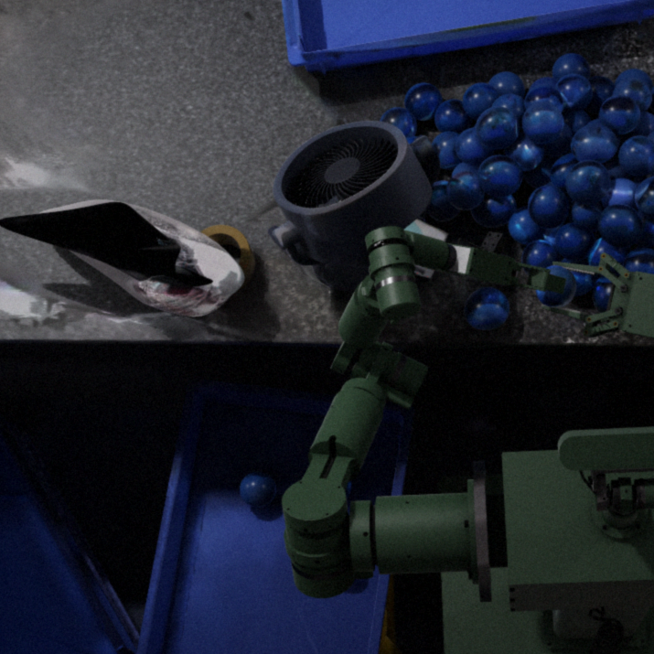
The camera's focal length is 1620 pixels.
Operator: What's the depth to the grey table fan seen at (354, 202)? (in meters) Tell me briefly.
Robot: Maybe 2.41 meters.
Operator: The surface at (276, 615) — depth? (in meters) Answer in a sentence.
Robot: The depth is 2.93 meters.
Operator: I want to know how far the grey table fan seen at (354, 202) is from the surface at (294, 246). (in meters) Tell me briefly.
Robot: Approximately 0.14 meters.
